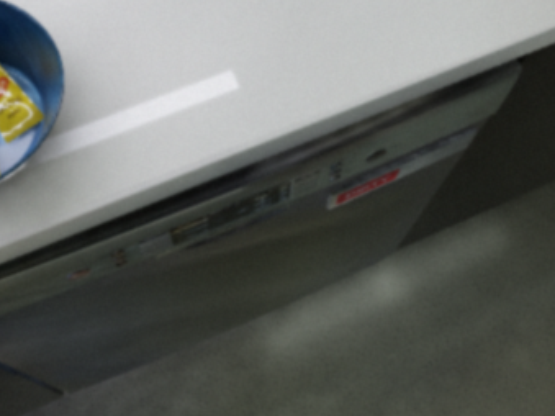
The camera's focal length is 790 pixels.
Operator: From where this photo was taken, how far away is the dishwasher door at [95, 326]? Give it in m.
Robot: Approximately 0.965 m.
Operator: dist the dishwasher door at [95, 326] to the surface at [149, 359]? Give it in m.
Robot: Approximately 0.366 m.
Operator: Are the camera and the surface at [90, 12] less than 0.4 m apart?
Robot: No.
Operator: The surface at [105, 267] from the surface at [90, 12], distance? Give it in m.
Robot: Approximately 0.237 m.
Operator: Need to know the nearer one: the surface at [223, 49] or the surface at [418, 189].
Robot: The surface at [223, 49].
Operator: Distance from the surface at [254, 295] to the surface at [418, 189]? Give it in m.
Robot: Approximately 0.312 m.
Operator: Order the surface at [149, 359] and the surface at [105, 267] by distance to the camera: which is closest?
Robot: The surface at [105, 267].
Operator: Camera-to-surface at [254, 295] range? Give it in m.
Robot: Approximately 1.186 m.
